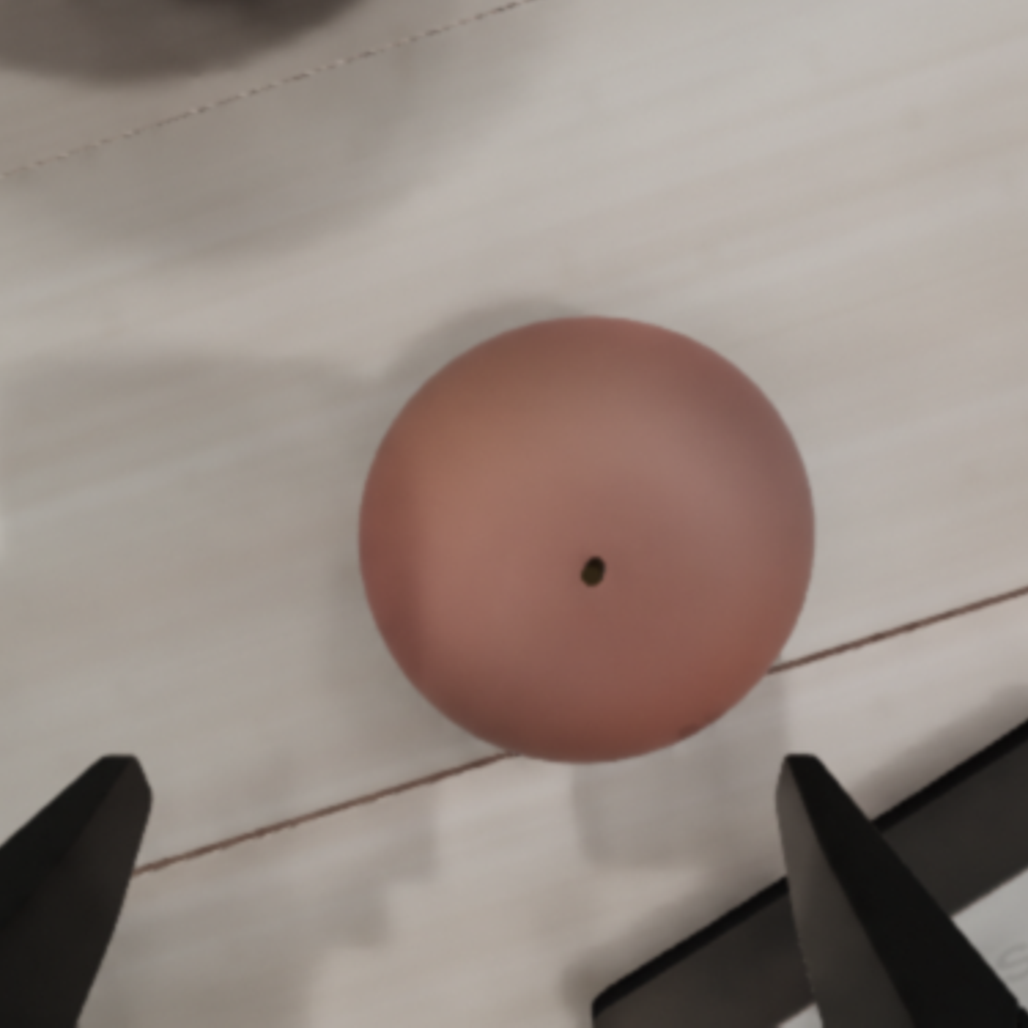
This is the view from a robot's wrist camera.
- the apple grip opening: 6 centimetres
